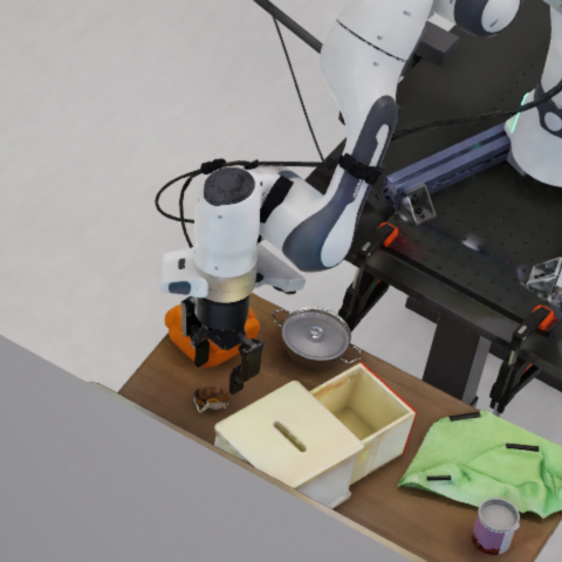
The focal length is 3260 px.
How much jaw opening does the can require?
[a] 0.03 meters
[b] 0.05 meters

[b]

What's the depth to the can?
[a] 4.50 meters
[b] 9.39 meters

[a]

I want to know how far the silver pot at (323, 310) is from the can at (495, 535).
[a] 1.18 meters
[b] 0.46 meters
[c] 0.74 meters

[b]

